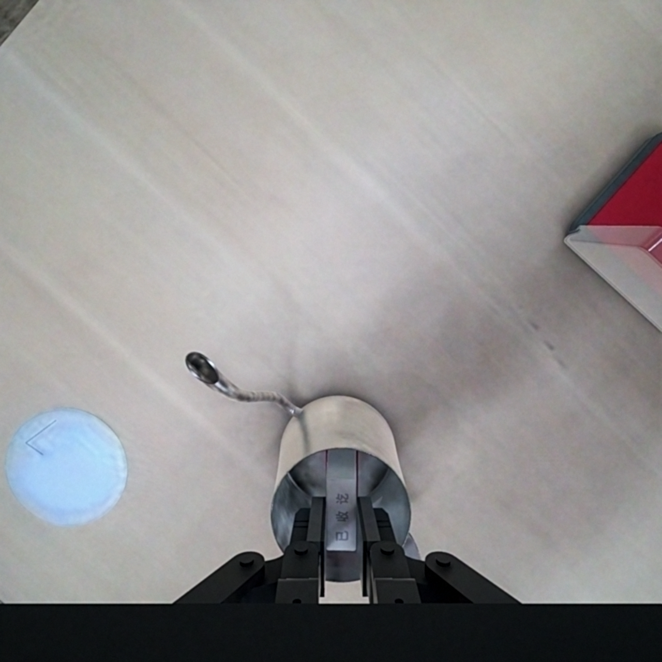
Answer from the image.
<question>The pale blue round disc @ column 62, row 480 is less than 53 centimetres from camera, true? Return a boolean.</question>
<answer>true</answer>
